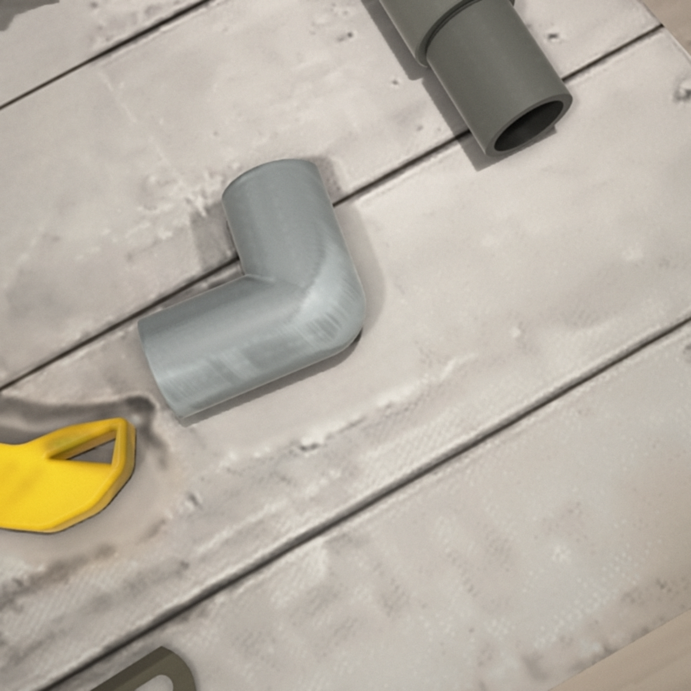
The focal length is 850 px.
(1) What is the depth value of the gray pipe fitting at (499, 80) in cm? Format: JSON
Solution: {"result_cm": 23.4}
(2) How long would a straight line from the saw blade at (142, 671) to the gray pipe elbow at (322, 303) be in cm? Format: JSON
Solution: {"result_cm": 10.6}
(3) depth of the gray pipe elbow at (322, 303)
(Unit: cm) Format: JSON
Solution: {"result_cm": 21.8}
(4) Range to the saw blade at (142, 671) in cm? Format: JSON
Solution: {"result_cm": 22.0}
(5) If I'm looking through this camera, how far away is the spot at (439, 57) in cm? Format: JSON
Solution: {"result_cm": 24.5}
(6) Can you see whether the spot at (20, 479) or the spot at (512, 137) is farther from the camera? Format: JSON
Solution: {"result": "spot at (512, 137)"}
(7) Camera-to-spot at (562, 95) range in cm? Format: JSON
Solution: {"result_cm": 23.5}
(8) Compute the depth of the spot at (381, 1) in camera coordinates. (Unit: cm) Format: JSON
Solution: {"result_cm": 25.7}
